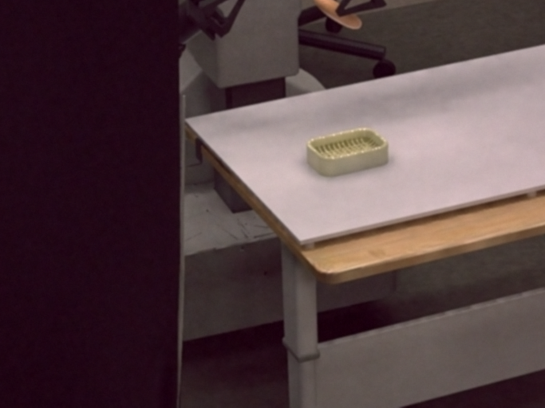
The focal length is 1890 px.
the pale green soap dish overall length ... 14 centimeters
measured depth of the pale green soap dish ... 303 centimeters
